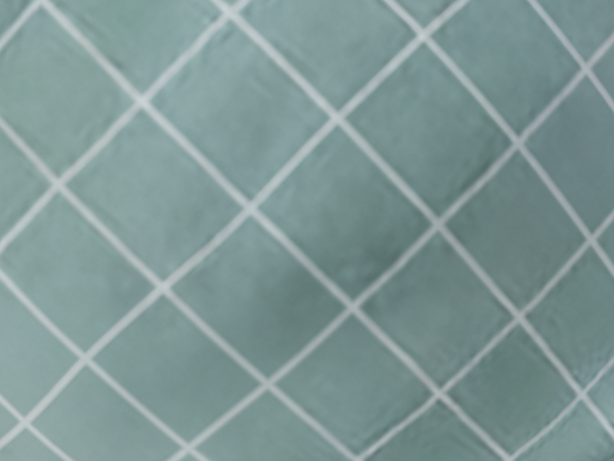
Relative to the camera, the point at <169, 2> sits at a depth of 6.3 inches.
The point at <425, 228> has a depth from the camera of 7.1 inches.
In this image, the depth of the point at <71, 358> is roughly 7.0 inches.
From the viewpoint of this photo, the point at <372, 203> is 7.0 inches away.
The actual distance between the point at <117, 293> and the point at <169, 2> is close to 3.8 inches.
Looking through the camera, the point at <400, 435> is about 7.7 inches away.
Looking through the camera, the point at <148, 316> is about 7.0 inches away.
